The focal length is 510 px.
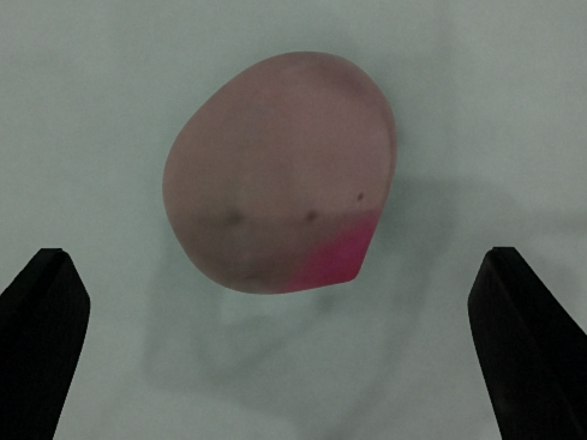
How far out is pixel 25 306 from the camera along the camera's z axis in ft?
0.317

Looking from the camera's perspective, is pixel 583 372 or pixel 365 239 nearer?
pixel 583 372

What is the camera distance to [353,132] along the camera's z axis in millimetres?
111

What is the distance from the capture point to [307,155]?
4.20 inches

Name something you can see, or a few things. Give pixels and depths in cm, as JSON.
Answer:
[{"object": "peach", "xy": [279, 209], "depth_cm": 10.9}]

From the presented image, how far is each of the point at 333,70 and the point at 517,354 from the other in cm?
7.1

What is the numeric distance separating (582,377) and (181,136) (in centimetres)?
9.2

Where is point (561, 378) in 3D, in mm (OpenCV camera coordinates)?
(44, 26, 85)

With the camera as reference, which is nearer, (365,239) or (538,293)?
(538,293)

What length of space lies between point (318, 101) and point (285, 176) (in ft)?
0.060

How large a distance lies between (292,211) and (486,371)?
55 millimetres

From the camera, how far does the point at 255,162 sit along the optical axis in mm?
107

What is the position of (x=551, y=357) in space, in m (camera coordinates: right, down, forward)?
(0.044, 0.023, 0.088)

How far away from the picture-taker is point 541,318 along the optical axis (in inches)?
3.71

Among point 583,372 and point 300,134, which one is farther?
point 300,134

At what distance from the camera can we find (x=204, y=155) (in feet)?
0.364

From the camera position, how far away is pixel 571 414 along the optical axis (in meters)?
0.082

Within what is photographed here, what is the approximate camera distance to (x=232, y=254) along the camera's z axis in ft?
0.384
